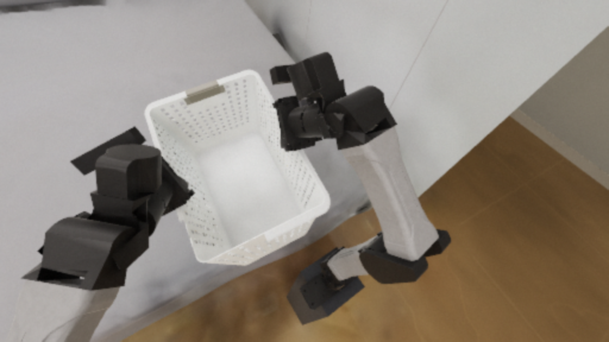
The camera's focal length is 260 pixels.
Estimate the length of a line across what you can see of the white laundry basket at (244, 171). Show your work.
Physical size ≈ 40.4 cm
Edges: (197, 86), (273, 250)
Size in the image = √((273 − 197)² + (250 − 86)²) = 181 px
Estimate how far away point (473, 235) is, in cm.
154.6
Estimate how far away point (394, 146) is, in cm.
34.1
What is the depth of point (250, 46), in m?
1.339
